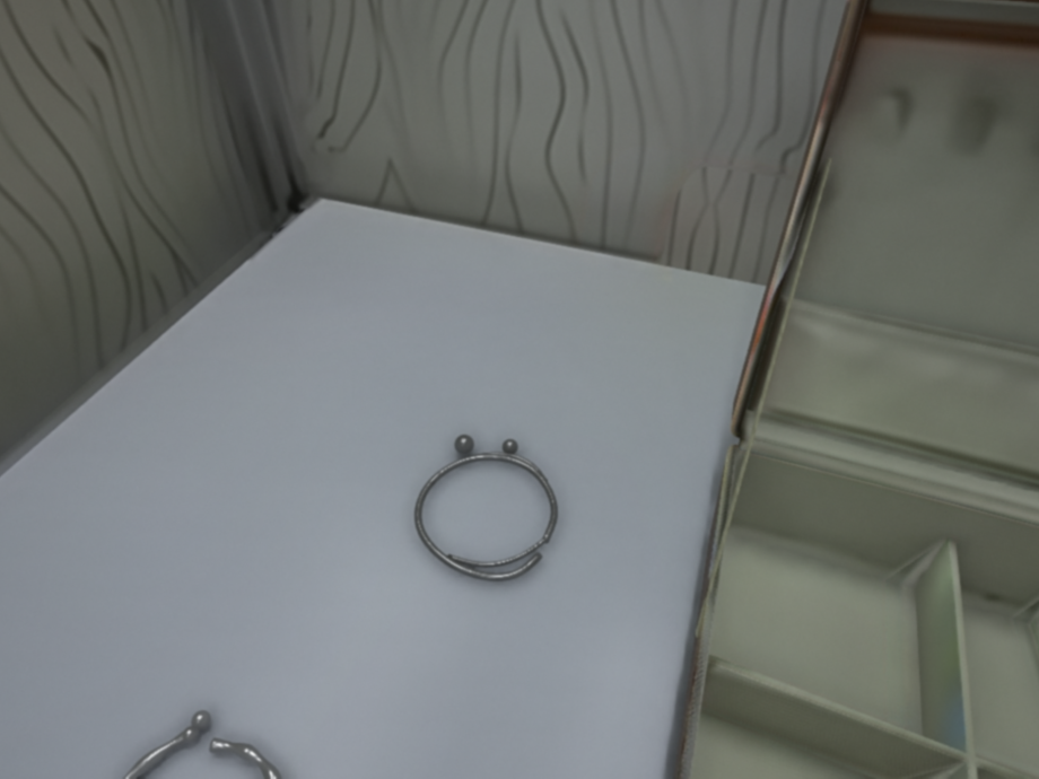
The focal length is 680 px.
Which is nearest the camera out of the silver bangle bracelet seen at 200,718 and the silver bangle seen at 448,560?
The silver bangle bracelet.
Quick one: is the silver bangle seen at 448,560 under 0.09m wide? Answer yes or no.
Yes.
